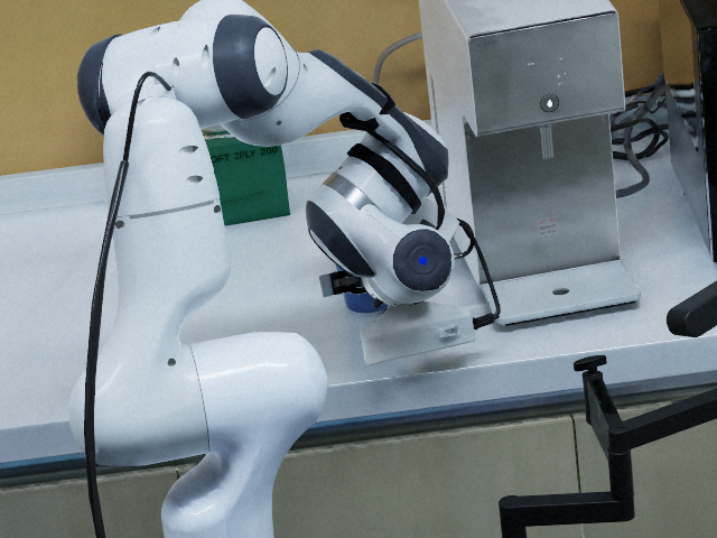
direct distance the drip tray at [547, 313]–the hose at [385, 53] (feet): 1.7
measured depth of the drip tray at [547, 313] (feet): 11.5
the hose at [385, 53] distance to camera (feet): 12.6
